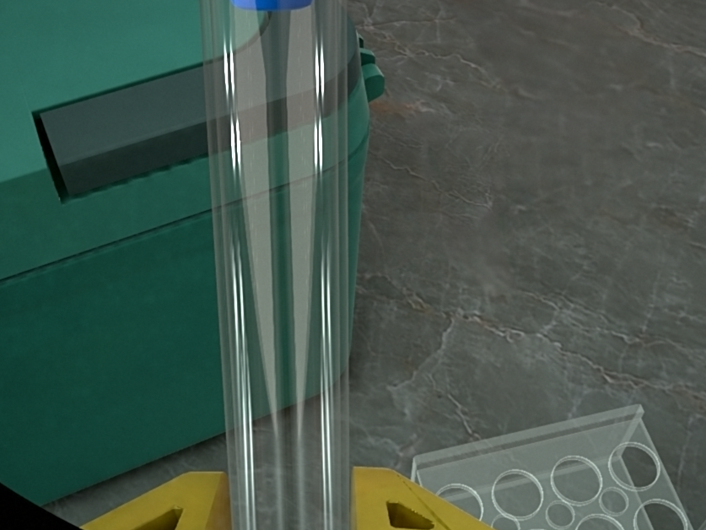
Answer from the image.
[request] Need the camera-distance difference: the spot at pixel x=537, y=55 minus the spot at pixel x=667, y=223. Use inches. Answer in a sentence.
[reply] The spot at pixel x=537, y=55 is more remote from the camera than the spot at pixel x=667, y=223 by 2.4 inches.
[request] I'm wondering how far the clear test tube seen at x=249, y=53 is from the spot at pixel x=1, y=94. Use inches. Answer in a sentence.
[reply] The distance of the spot at pixel x=1, y=94 from the clear test tube seen at x=249, y=53 is about 5.6 inches.
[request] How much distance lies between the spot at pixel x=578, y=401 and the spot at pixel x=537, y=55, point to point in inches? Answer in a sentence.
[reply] The estimated distance from the spot at pixel x=537, y=55 to the spot at pixel x=578, y=401 is 7.3 inches.
